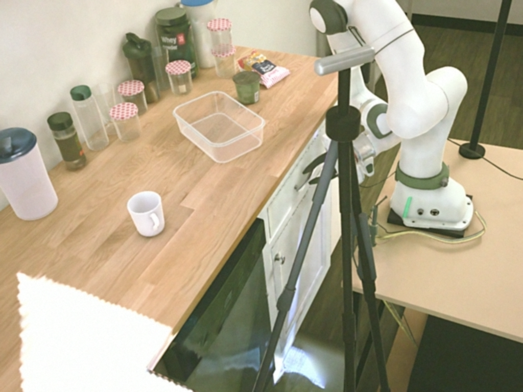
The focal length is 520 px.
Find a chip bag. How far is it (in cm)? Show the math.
Pixel: (269, 73)
Opposite edges: (243, 57), (279, 80)
Size in pixels = sqrt((279 - 243)^2 + (80 - 57)^2) = 43 px
Actual size: about 15.5 cm
Distance = focal length * actual size / size in pixels = 520 * 15.5 / 43 = 187.4 cm
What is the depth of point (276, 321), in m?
1.321
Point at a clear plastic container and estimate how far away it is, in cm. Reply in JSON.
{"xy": [227, 128], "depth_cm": 162.7}
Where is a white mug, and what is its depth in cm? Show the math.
Pixel: (138, 209)
Opposite edges: (139, 192), (158, 233)
Size in pixels = sqrt((158 - 139)^2 + (233 - 192)^2) = 45 px
Actual size: about 11.1 cm
Distance = focal length * actual size / size in pixels = 520 * 11.1 / 45 = 128.3 cm
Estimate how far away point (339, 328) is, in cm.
211.7
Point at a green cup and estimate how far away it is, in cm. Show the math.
Pixel: (247, 97)
Opposite edges: (245, 71), (254, 103)
Size in pixels = sqrt((254 - 245)^2 + (103 - 71)^2) = 33 px
Actual size: about 11.3 cm
Distance = focal length * actual size / size in pixels = 520 * 11.3 / 33 = 178.1 cm
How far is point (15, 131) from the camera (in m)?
1.300
